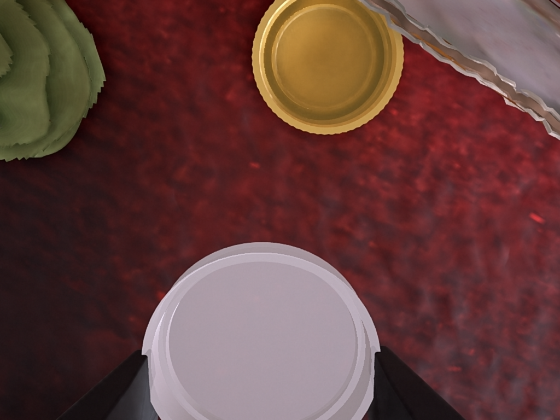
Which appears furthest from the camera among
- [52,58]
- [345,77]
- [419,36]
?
[345,77]

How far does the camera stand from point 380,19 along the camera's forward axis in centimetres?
12.3

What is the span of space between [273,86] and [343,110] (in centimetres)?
1.7

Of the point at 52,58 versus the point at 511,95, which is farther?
the point at 52,58

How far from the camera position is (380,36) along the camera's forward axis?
0.432 feet

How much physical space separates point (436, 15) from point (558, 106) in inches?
0.98

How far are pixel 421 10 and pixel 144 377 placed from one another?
0.251 ft

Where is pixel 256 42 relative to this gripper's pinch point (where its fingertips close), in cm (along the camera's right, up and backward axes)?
(-0.1, 6.6, -0.9)

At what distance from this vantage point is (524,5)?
0.12 m

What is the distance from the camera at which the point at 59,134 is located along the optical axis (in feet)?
0.40

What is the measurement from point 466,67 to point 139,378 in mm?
73

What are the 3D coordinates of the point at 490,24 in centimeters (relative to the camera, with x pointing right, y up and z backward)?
(3.7, 3.3, -10.3)

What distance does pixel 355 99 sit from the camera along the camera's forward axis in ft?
0.44

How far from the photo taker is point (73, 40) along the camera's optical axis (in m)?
0.12

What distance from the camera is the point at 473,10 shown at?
0.338 feet

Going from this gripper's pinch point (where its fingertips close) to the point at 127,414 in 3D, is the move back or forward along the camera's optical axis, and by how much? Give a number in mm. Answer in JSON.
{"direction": "back", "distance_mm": 22}

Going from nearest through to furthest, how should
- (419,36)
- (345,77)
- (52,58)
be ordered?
(419,36) < (52,58) < (345,77)

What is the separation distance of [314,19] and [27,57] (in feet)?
0.20

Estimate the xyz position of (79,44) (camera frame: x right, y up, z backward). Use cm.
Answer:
(-4.2, 3.5, -12.3)

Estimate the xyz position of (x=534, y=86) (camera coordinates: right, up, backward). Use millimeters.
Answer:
(42, 20, -95)

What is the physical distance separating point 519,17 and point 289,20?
0.155 feet

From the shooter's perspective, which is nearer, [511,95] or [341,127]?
[511,95]

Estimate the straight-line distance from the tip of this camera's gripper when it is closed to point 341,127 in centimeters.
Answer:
5.4

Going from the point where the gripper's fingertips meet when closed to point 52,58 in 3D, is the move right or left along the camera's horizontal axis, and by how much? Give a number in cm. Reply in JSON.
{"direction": "left", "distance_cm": 4.1}

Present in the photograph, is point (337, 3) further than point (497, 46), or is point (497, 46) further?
point (337, 3)

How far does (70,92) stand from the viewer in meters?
0.12

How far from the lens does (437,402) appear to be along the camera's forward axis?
0.08 m
